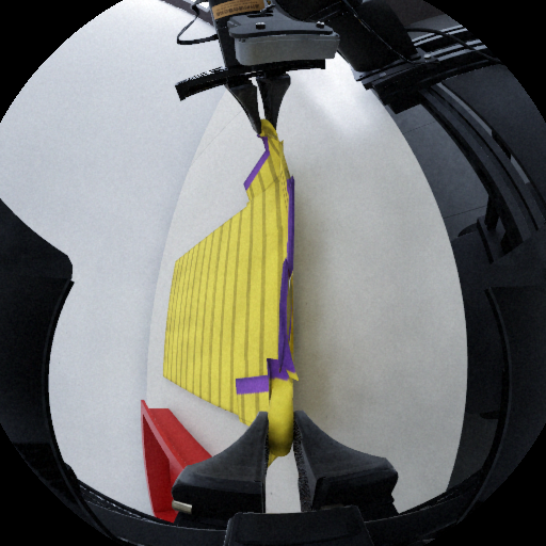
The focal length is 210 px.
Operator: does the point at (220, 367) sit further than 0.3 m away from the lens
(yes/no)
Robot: no
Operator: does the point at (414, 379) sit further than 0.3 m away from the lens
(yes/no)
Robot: no
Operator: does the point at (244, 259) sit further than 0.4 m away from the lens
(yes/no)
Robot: no
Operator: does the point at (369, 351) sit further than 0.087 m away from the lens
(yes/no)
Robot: yes
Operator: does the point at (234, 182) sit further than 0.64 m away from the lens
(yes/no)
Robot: no
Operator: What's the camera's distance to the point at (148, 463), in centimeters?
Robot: 27.7 cm
